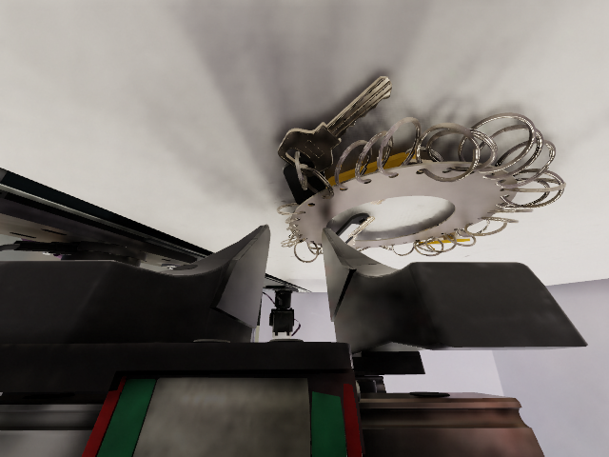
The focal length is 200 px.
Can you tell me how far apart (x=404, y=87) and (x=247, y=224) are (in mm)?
153

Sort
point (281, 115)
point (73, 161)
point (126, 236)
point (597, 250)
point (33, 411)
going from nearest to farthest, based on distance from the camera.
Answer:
point (33, 411) < point (281, 115) < point (73, 161) < point (126, 236) < point (597, 250)

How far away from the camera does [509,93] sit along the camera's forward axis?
7.0 cm

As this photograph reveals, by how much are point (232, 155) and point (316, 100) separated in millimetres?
50

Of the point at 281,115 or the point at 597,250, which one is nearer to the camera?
the point at 281,115

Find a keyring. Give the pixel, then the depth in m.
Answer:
(475, 208), 0.125 m

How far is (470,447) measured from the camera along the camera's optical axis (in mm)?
25

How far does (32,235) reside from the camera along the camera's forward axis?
0.182m

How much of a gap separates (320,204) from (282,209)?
0.165 ft

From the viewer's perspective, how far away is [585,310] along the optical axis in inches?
18.76

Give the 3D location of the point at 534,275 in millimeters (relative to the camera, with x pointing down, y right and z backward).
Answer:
(8, 38, -34)

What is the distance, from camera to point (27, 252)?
309 mm

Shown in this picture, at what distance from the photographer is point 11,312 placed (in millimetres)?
29

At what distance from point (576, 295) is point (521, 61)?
2.529ft

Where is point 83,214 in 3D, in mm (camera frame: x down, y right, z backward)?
(-12, -191, -175)

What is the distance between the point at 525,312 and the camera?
0.030 metres

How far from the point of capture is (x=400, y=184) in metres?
0.097

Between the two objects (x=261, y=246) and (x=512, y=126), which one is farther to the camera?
(x=261, y=246)
